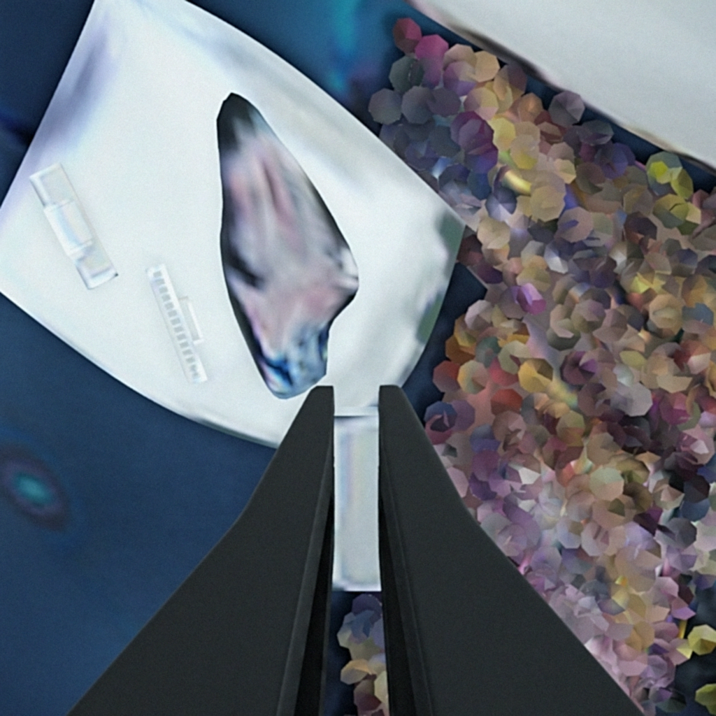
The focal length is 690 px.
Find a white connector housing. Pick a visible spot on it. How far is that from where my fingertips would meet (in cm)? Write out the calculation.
Where the fingertips would meet: pixel (356, 412), depth ≈ 10.6 cm
White connector housing: pixel (82, 235), depth ≈ 16.1 cm
Ahead = object depth − fingertip depth = 16.1 − 10.6 = 5.5 cm
Right of the fingertips ≈ -6.4 cm
Down from the fingertips ≈ -3.7 cm
Straight-line distance = √(ahead² + right² + down²) = √(5.5² + (-6.4)² + (-3.7)²) = 9.2 cm
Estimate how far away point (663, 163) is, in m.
0.176
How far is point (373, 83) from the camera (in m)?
0.173
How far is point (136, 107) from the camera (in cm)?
15.8
